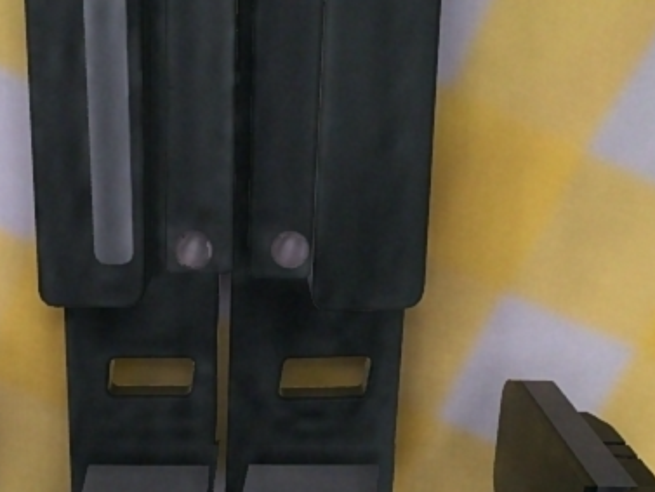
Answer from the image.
In the real scene, the spot at x=284, y=308 and the spot at x=66, y=246 are separated by 3.9 centimetres, point to point.
In the real scene, the spot at x=92, y=445 and the spot at x=501, y=346 are separated by 7.8 centimetres, point to point.
In the real scene, the spot at x=391, y=70 and the spot at x=162, y=153 are separated by 4.1 centimetres, point to point.
